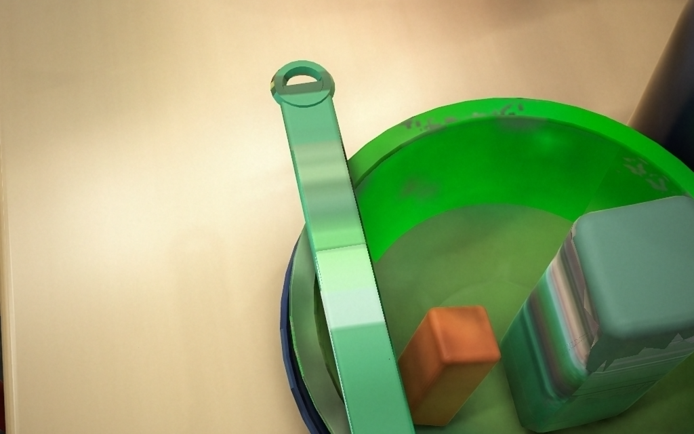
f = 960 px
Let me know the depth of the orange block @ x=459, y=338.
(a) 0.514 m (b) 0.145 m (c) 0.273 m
c
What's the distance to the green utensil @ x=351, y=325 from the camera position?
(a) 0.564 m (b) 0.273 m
b
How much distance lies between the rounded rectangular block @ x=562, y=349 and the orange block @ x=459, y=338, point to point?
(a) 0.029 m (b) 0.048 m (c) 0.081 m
a
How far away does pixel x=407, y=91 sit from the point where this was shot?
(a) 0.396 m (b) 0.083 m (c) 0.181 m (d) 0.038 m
a
